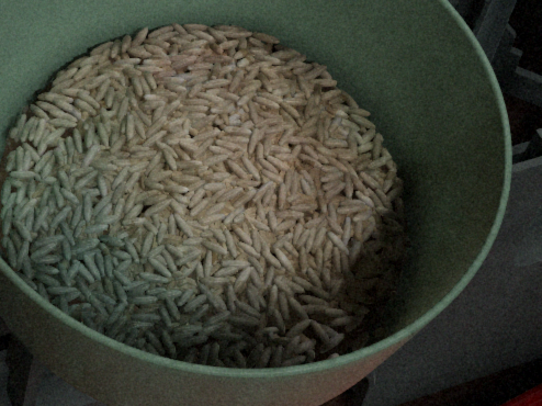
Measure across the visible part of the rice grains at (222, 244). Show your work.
Actual span ≈ 2.6 cm
Edge pixels: (159, 217), (270, 264)
Span in pixels = sqrt((270 - 159)^2 + (264 - 217)^2) = 121 px
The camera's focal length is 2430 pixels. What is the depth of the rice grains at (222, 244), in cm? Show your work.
Depth = focal length * actual span / span in pixels = 2430 * 2.6 / 121 = 52.2 cm
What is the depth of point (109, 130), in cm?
53.0
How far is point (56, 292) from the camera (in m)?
0.515
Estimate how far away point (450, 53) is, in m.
0.520
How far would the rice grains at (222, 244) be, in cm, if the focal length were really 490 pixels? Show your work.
Depth = focal length * actual span / span in pixels = 490 * 2.6 / 121 = 10.5 cm
